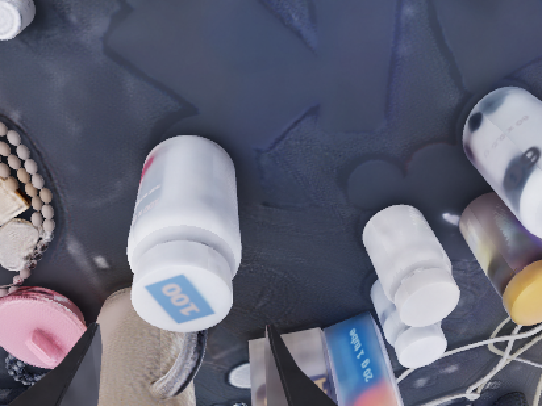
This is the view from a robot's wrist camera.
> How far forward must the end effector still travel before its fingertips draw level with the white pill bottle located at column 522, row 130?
Close to 2.1 in.
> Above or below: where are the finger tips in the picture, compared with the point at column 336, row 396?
In the picture, the finger tips are above the point at column 336, row 396.
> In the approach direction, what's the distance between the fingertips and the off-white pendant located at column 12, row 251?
4.7 in ahead.
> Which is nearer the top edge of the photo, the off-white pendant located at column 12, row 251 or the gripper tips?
The off-white pendant located at column 12, row 251 is closer to the top edge than the gripper tips.
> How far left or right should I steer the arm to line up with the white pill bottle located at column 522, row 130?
Estimate: 6.4 in right.
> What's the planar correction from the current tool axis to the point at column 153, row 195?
The in-plane displacement from the gripper axis to the point at column 153, row 195 amounts to 0.6 in left and 1.5 in up.
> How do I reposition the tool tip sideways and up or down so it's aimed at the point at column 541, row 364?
Translate 13.0 in right and 6.8 in down.
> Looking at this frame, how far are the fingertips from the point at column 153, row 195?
Approximately 2.7 in.
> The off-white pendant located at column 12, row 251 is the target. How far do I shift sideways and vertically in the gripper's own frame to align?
To line the gripper up with the off-white pendant located at column 12, row 251 in its own frame, it should move 4.5 in left and 0.7 in down.
